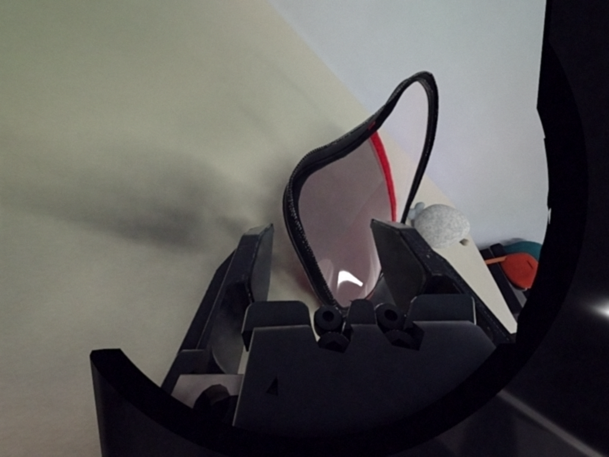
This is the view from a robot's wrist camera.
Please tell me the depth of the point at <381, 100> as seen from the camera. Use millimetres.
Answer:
It's about 601 mm away.
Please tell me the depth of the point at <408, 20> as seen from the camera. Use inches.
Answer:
Roughly 18.1 in from the viewpoint.
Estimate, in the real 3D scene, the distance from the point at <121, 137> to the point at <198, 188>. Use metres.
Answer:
0.047 m or so.
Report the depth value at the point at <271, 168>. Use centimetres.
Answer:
Somewhere near 18.6 cm.
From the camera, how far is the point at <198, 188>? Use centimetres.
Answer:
That's 12.9 cm.
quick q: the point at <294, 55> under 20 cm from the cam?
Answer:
no
